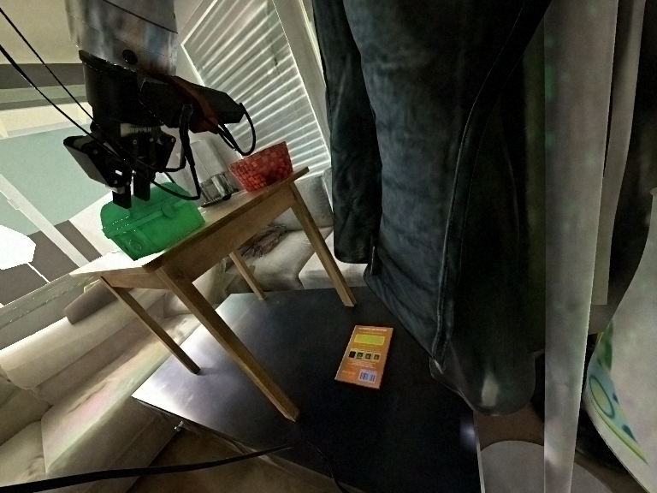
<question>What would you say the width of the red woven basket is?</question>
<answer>Around 8.5 cm</answer>
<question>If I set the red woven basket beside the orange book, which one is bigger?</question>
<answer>The orange book</answer>
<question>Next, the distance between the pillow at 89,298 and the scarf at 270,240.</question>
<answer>Around 117.1 cm</answer>
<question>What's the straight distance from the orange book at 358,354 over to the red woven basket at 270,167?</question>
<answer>Around 60.1 cm</answer>
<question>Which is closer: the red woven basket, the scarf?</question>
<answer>The red woven basket</answer>
